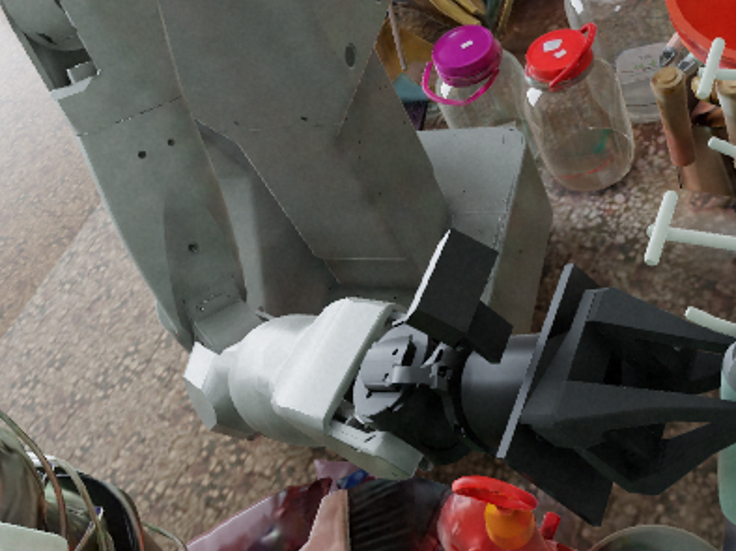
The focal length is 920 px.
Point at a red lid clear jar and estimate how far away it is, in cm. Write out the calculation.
Position in the image: (583, 107)
Opposite edges: (532, 135), (627, 108)
Size in the image = √((627 − 532)² + (135 − 108)²) = 99 px
Physical size ≈ 17.4 cm
Depth = focal length × physical size ÷ size in the image = 920 × 17.4 ÷ 99 = 161.7 cm
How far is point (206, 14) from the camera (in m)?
1.069
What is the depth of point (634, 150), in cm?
174.4
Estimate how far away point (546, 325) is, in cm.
43.8
